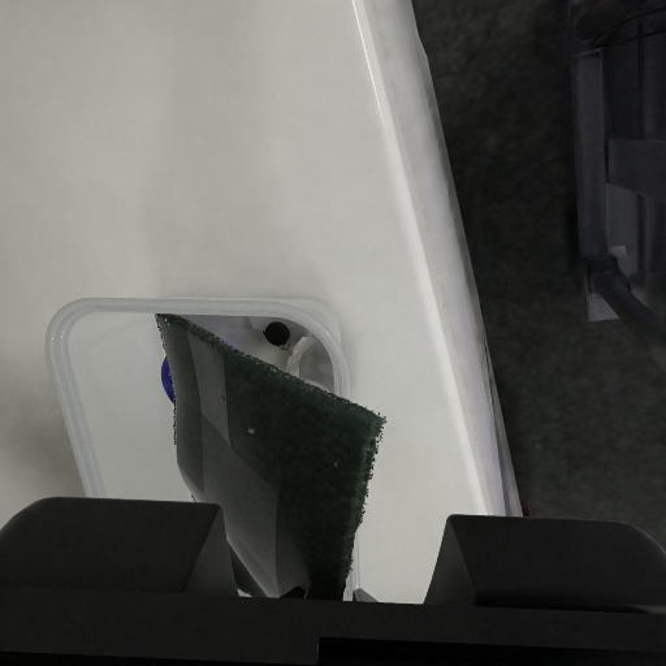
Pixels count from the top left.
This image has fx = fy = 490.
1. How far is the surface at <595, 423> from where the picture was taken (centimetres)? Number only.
113.9
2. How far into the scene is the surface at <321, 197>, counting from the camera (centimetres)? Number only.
19.2
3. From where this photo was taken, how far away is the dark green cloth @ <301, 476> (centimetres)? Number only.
14.0
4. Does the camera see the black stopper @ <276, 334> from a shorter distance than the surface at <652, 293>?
yes
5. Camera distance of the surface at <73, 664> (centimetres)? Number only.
3.3
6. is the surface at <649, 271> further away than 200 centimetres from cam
no
